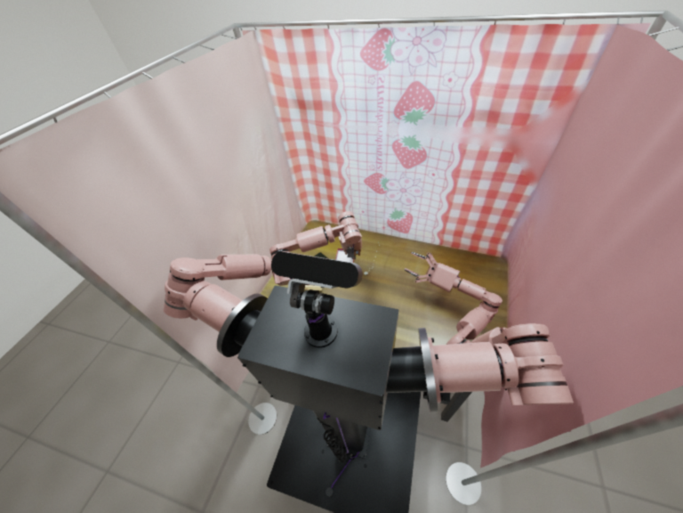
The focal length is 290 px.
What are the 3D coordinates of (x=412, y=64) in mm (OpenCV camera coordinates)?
(222, -601, 899)

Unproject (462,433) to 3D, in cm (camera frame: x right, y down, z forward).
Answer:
(64.3, 93.3, 151.3)

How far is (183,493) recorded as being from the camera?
57.23 inches

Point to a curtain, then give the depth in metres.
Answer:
(493,126), 0.944 metres

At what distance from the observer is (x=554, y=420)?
655 millimetres

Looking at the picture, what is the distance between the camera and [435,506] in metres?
1.33

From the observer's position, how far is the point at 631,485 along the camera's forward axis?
4.323 ft

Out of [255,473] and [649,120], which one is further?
[255,473]

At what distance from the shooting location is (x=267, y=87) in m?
1.11

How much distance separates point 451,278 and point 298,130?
0.86 m

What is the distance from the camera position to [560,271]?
31.19 inches

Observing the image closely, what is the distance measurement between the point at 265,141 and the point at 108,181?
61.4 cm

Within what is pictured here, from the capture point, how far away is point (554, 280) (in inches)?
32.19

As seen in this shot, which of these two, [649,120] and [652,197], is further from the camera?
[649,120]

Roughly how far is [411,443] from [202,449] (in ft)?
3.73

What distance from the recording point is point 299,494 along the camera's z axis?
1152 millimetres

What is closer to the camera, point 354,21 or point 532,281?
point 354,21

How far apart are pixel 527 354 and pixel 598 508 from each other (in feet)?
4.71
